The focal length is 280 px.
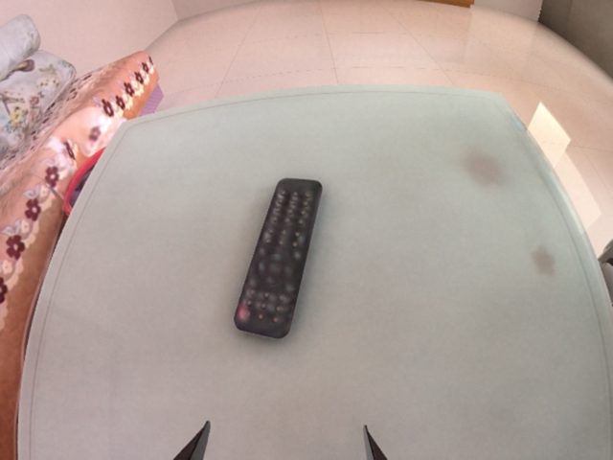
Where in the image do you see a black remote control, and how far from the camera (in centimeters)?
[269,287], 21.8 centimeters

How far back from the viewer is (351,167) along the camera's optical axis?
0.991ft

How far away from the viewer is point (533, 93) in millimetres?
1132

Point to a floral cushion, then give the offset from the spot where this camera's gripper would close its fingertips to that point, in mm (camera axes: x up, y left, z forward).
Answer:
(28,80), offset (749, 1218, 575)

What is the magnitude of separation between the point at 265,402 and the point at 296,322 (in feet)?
0.23

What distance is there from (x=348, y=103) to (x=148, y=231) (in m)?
0.31

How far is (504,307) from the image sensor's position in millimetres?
201

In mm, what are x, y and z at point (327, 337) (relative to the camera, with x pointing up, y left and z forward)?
(-84, -16, 210)

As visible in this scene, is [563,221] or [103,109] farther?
[103,109]

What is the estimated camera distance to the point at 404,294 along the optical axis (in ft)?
0.72

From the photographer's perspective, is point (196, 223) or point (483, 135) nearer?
point (196, 223)

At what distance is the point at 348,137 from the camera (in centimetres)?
33.0

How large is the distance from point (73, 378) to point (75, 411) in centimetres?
3.7

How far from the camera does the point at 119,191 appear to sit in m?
0.33

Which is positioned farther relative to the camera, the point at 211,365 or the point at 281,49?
the point at 281,49

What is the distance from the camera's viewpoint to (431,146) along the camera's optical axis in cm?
31.1

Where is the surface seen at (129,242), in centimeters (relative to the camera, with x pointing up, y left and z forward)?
(-1.5, 20.2, 27.9)

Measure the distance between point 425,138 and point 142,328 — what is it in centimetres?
37.9

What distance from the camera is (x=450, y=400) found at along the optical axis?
0.17m
